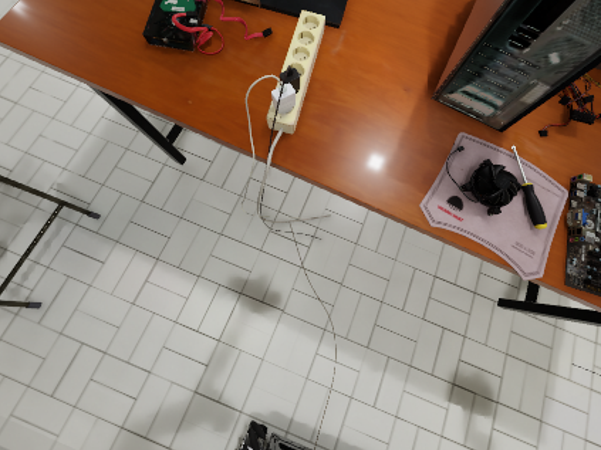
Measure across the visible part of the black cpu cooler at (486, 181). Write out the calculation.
Real span ≈ 8.9 cm
Edges: (474, 171), (509, 202)
Apparent span = √((509 − 474)² + (202 − 171)²) = 47 px
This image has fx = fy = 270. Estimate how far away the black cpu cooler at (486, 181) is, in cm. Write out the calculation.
Depth = focal length × real span / apparent span = 270 × 8.9 / 47 = 51.1 cm
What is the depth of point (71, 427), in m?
1.031
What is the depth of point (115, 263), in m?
1.187
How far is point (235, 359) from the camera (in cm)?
113.0
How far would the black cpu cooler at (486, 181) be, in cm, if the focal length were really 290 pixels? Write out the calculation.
Depth = focal length × real span / apparent span = 290 × 8.9 / 47 = 54.9 cm
